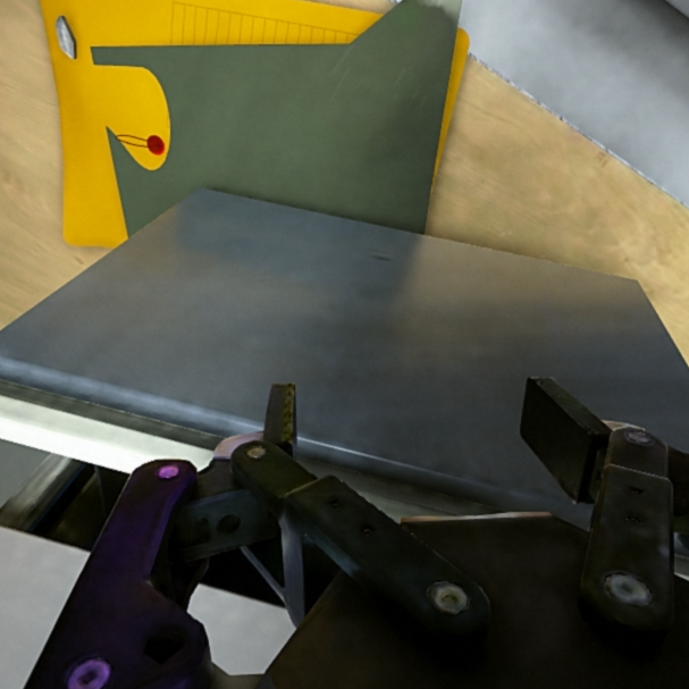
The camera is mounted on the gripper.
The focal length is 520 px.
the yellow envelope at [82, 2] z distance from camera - 43 centimetres
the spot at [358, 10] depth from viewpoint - 40 centimetres
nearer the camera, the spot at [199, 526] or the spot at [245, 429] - the spot at [199, 526]
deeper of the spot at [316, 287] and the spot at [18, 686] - the spot at [316, 287]
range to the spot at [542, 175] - 45 centimetres
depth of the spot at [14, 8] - 45 centimetres
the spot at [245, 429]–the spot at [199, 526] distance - 12 centimetres
